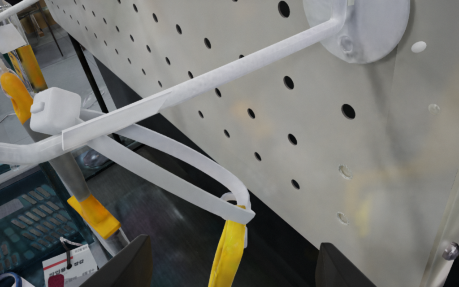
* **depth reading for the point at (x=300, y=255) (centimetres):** 37.8
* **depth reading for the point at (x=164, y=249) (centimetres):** 53.2
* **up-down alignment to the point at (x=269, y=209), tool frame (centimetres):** 16.7 down
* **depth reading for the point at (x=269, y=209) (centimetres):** 39.2
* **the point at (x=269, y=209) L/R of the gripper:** right
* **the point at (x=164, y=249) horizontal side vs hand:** left
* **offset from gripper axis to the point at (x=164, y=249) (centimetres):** 10.7 to the left and 30.7 down
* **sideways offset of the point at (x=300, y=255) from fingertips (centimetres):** 6.5 to the right
